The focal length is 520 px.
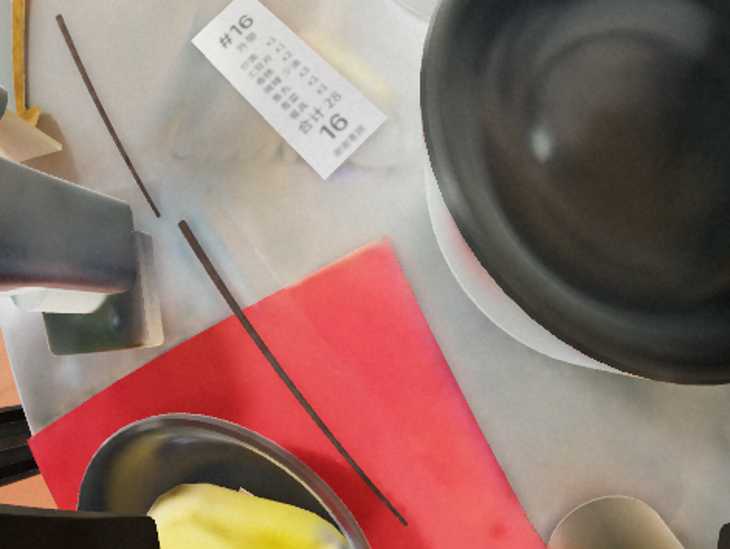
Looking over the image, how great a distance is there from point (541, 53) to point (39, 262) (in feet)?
0.884

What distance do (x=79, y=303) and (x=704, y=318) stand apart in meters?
0.347

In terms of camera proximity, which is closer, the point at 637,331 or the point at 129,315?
the point at 637,331

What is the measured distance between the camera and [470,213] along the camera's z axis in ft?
0.516

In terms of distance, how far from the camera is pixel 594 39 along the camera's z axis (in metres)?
0.206

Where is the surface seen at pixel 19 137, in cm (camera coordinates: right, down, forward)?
(-22.8, -8.0, 27.9)

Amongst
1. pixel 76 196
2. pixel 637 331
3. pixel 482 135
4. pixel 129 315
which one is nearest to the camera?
pixel 637 331

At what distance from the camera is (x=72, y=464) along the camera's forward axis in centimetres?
34.8

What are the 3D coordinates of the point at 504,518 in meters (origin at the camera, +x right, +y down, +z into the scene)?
(0.081, 0.154, 0.291)

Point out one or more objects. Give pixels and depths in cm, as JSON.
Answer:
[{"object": "thin dark chopstick", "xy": [259, 345], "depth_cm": 32.2}, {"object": "white paper order slip", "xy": [279, 70], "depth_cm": 33.8}, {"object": "yellow banana", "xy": [265, 538], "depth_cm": 27.7}]

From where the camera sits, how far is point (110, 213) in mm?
315

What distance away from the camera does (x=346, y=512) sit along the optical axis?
25.3 cm

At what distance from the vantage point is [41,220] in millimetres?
245

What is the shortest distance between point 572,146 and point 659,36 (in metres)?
0.078

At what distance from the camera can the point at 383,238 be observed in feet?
1.034

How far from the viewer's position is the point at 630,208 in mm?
197

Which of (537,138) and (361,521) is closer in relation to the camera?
(537,138)

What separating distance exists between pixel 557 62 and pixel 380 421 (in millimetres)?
224
